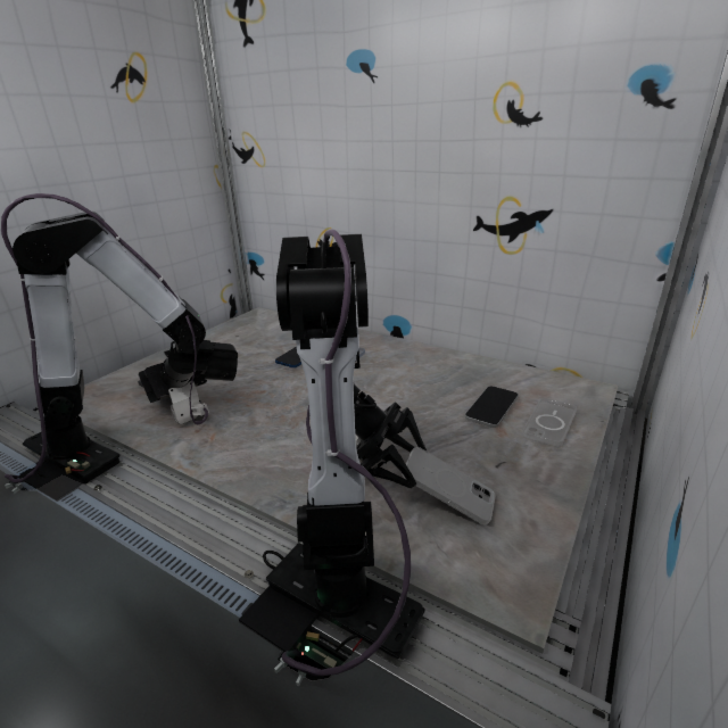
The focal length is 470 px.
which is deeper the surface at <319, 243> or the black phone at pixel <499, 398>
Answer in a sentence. Of the pair the surface at <319, 243> and the black phone at pixel <499, 398>, the one farther out is the surface at <319, 243>.
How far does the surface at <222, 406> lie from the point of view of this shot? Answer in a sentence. The camera is separated from the surface at <222, 406> by 104.0 cm.
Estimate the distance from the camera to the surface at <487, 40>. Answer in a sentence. The surface at <487, 40> is at a depth of 96.6 cm.
